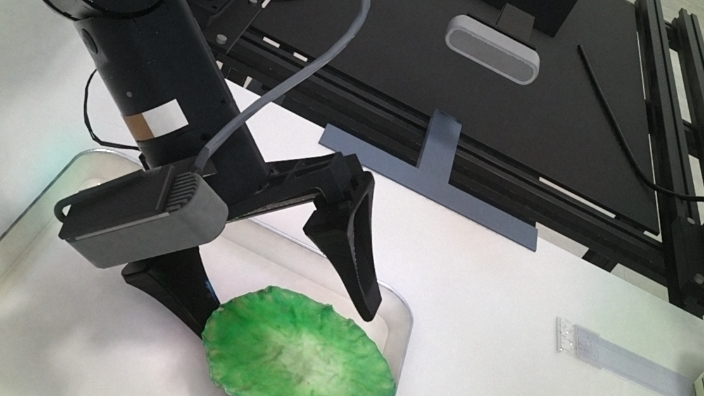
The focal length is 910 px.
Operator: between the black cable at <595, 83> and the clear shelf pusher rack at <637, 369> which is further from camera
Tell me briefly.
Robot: The black cable is farther.
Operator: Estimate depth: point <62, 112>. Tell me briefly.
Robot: Somewhere near 668 mm.
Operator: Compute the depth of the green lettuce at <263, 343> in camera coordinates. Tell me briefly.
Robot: It's roughly 548 mm from the lens.
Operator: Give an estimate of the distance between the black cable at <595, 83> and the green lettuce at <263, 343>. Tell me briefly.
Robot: 772 mm
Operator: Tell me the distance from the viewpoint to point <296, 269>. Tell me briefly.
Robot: Point <296, 269> sits about 631 mm away.
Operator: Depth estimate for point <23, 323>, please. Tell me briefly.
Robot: 514 mm.
